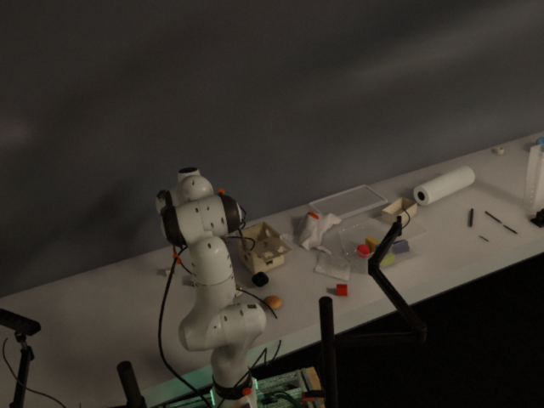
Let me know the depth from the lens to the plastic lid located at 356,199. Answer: Approximately 2.53 m.
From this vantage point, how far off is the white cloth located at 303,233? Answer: 2.27 m or so.
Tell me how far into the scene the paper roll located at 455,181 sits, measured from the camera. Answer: Approximately 2.44 m.
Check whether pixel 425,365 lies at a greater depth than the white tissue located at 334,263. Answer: yep
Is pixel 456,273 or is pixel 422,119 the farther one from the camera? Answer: Pixel 422,119 is further away.
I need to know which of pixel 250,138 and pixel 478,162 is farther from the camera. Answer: Pixel 478,162, I'd say.
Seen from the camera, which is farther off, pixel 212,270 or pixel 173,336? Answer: Pixel 173,336 is further.
